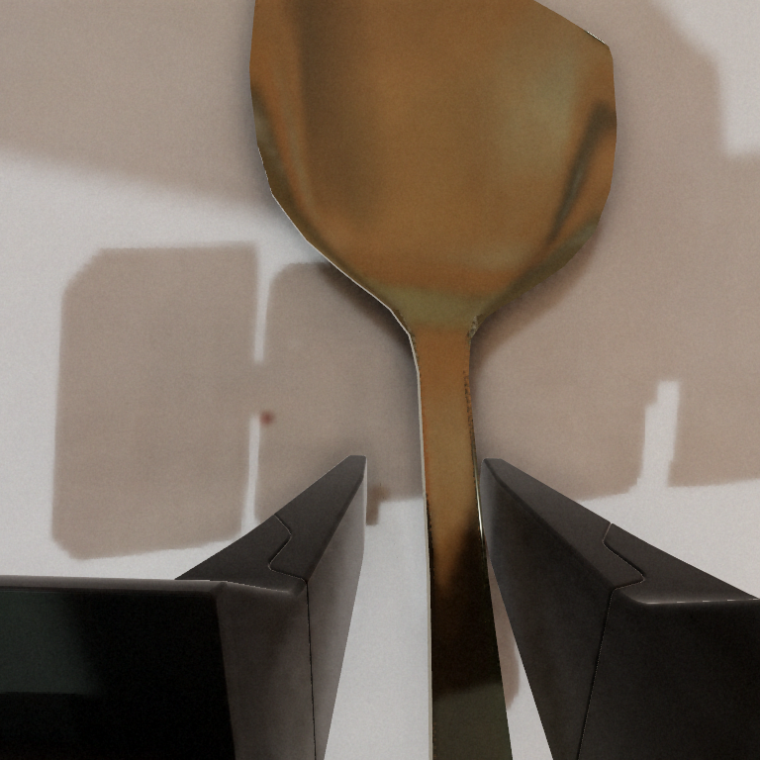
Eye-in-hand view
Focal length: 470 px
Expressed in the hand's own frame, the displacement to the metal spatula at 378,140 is 0.011 m to the left, 0.075 m up and 0.038 m forward.
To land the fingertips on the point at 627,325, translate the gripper 0.059 m to the right, 0.028 m up and 0.038 m forward.
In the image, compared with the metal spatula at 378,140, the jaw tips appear lower.
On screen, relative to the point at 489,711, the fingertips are higher.
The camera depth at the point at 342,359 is 0.121 m.
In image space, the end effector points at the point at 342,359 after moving up.
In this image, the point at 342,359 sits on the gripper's left.
